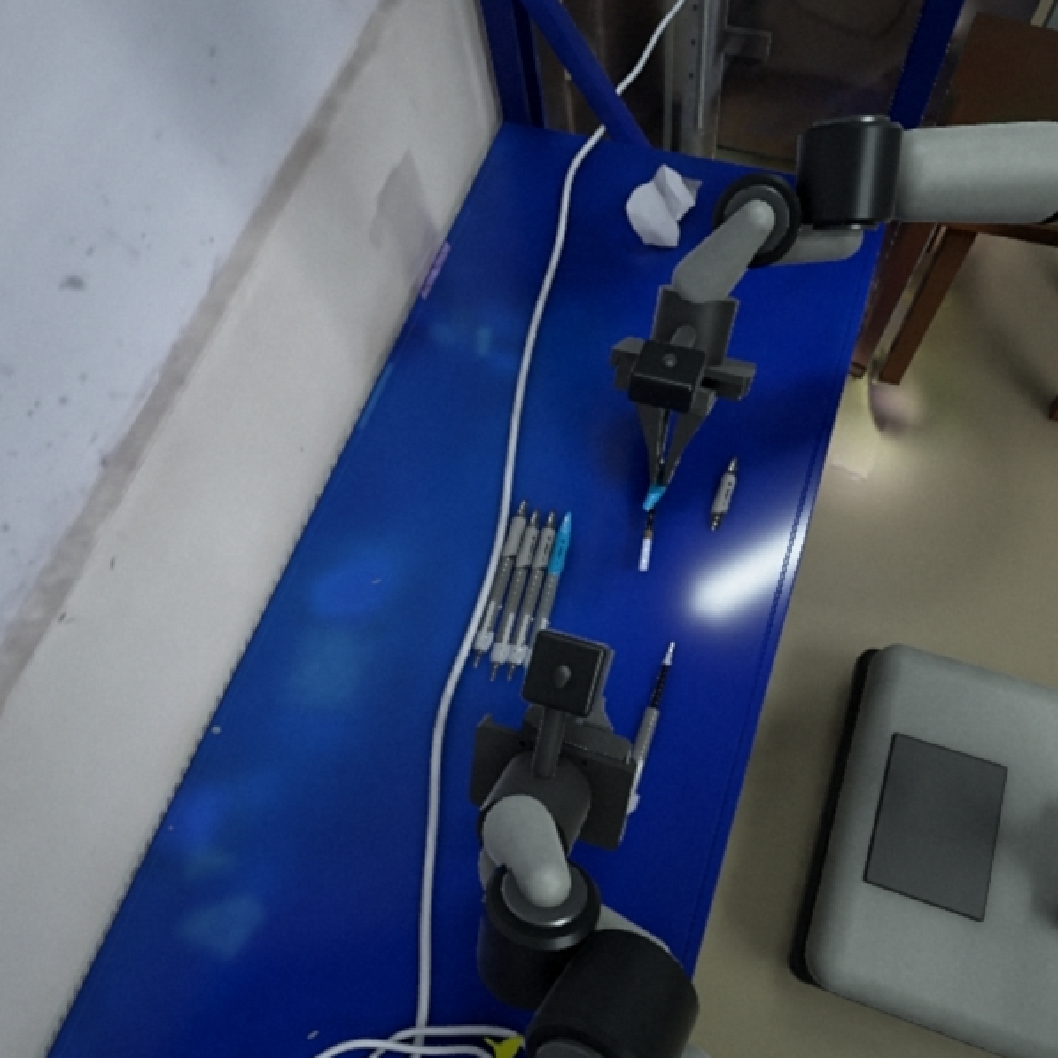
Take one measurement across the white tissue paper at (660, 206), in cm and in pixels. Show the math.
Physical span ~ 5.0 cm
Edge pixels: (632, 195), (682, 215)
Apparent span = sqrt((682 - 632)**2 + (215 - 195)**2) = 54 px
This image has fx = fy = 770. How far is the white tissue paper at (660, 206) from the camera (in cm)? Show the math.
Depth = focal length * physical span / apparent span = 770 * 5.0 / 54 = 71.3 cm
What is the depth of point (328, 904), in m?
0.546
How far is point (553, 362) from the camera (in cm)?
69.4
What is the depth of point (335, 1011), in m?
0.522
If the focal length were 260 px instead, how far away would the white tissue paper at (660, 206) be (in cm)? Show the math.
Depth = focal length * physical span / apparent span = 260 * 5.0 / 54 = 24.1 cm
